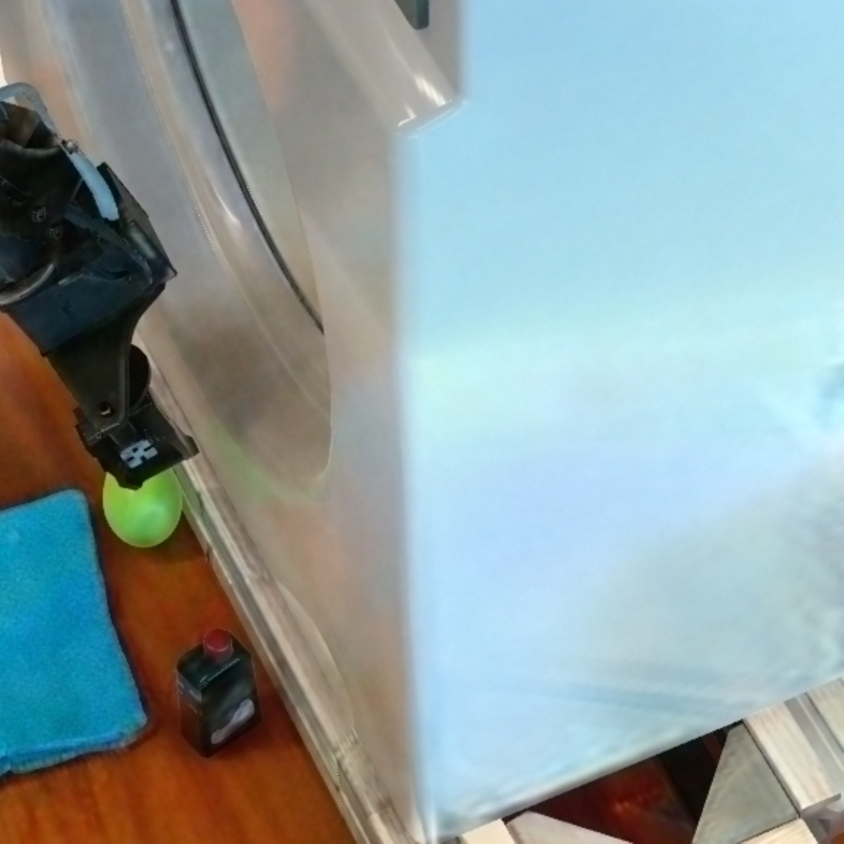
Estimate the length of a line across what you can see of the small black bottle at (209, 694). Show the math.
Physical span ≈ 2.7 cm
Endpoints: (178, 700), (257, 686)
Apparent span = √((257 - 178)² + (700 - 686)²) = 80 px
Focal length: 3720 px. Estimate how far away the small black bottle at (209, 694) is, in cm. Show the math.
Depth = focal length · physical span / apparent span = 3720 · 2.7 / 80 = 125.5 cm
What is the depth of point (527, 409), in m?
1.023
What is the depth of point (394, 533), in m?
1.061
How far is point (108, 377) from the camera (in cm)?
120.2
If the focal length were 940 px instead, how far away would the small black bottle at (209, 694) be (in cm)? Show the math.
Depth = focal length · physical span / apparent span = 940 · 2.7 / 80 = 31.7 cm
